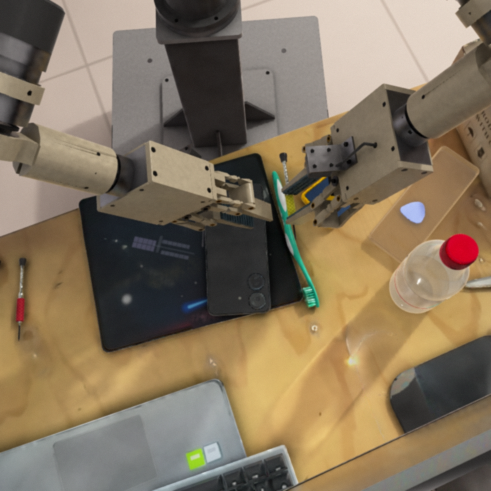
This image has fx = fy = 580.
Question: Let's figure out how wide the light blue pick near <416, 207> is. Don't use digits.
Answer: twenty-eight millimetres

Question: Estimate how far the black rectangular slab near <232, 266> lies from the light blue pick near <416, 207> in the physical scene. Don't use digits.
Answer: two hundred fifty-five millimetres

